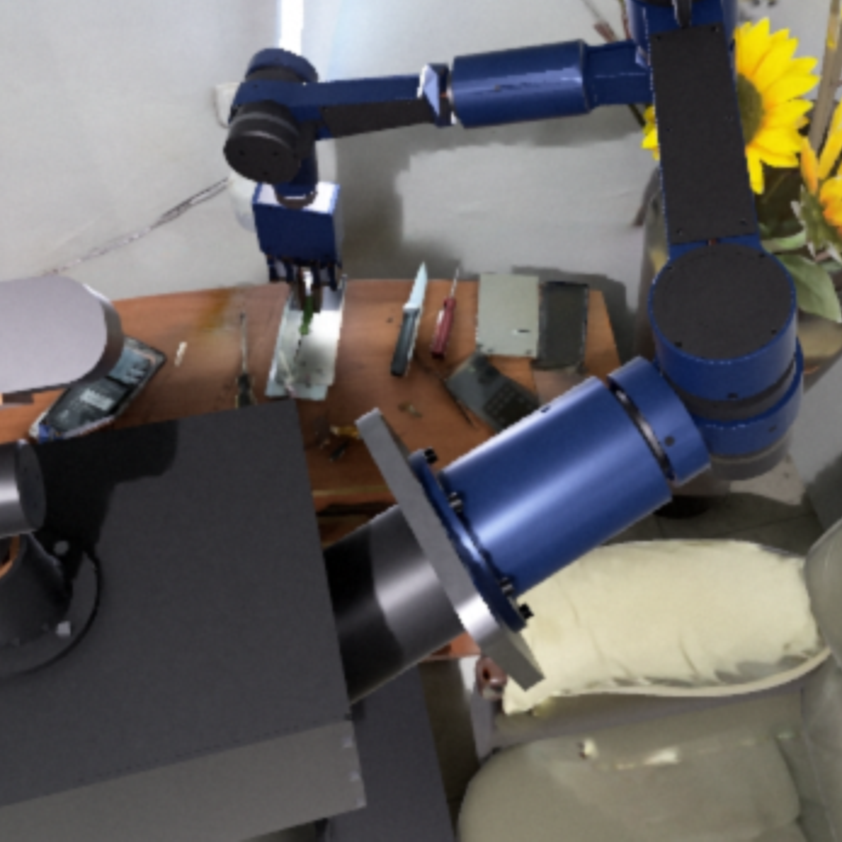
range the dark grey rectangular slab at <554, 345> to the brown vase at <806, 154>: 360 millimeters
range the flat grey plate at <508, 328> to the black handled knife at <404, 353>: 131 millimeters
width across the flat grey plate: 73 millimeters
the flat grey plate camera range: 1231 millimeters
